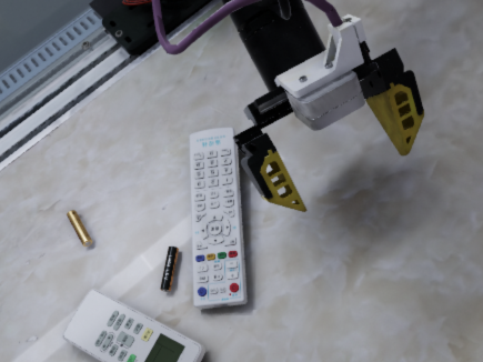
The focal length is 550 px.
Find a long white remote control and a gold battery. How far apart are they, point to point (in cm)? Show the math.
Long white remote control: at (209, 146), depth ~ 55.9 cm
Gold battery: at (86, 237), depth ~ 55.7 cm
Offset across the image ~ 15.5 cm
Depth offset = 55.9 - 55.7 = 0.2 cm
Distance = sqrt(offset across the image**2 + depth offset**2) = sqrt(15.5**2 + 0.2**2) = 15.5 cm
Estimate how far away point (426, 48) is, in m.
0.586
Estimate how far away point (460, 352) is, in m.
0.459
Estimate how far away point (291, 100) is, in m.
0.383
